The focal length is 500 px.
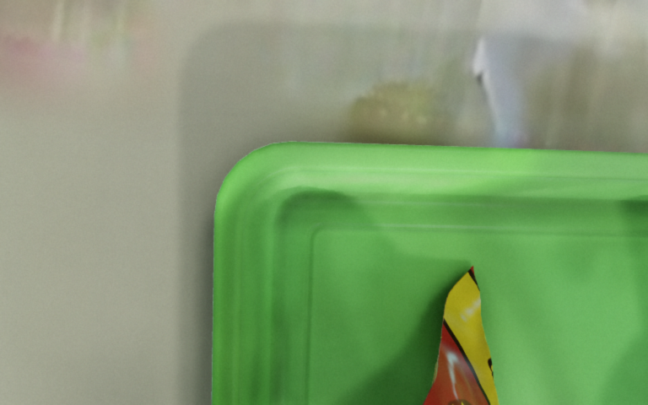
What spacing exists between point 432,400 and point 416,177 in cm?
7.7

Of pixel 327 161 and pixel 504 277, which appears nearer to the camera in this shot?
pixel 327 161

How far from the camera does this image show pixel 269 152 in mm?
170

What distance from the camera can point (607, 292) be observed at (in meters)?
0.239

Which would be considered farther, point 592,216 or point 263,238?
point 592,216

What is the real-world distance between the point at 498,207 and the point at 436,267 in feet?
0.130

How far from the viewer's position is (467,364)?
0.203 m

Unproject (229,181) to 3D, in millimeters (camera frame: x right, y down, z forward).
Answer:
(-32, -7, 170)

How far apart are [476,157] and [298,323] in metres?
0.111

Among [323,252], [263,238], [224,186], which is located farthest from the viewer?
[323,252]

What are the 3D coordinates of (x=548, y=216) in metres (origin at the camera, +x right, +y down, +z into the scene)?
(0.105, 0.007, 0.233)

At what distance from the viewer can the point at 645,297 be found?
0.789 feet

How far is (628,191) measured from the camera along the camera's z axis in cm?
20.6

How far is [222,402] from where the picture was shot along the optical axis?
0.177m

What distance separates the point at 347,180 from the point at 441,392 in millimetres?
83

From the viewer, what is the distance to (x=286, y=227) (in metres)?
0.223

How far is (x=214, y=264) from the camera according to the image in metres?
0.173

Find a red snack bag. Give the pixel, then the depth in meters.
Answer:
[461, 323], 0.212 meters
